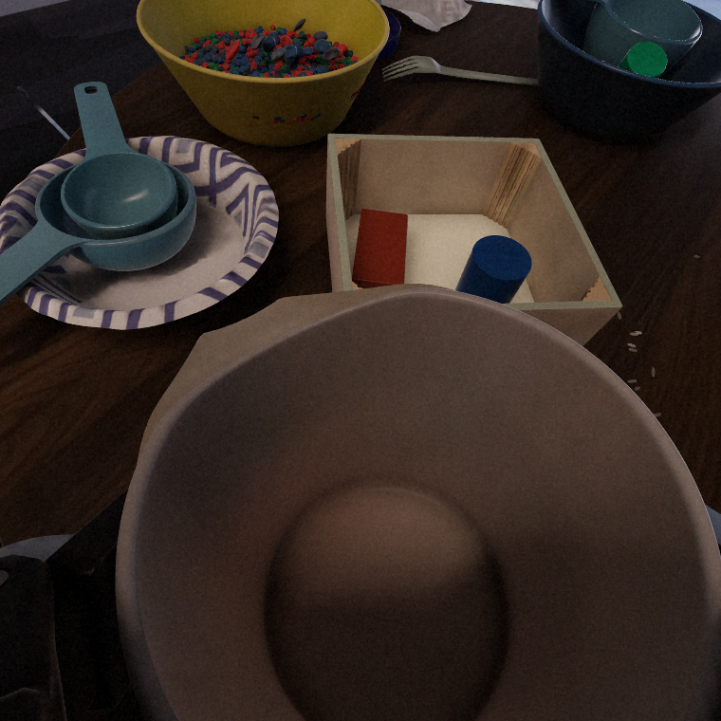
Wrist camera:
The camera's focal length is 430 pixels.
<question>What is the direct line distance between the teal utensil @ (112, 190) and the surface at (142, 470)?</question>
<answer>Approximately 272 mm.</answer>
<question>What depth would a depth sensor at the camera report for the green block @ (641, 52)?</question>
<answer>Approximately 316 mm.</answer>
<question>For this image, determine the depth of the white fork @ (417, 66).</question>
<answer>Approximately 395 mm.</answer>
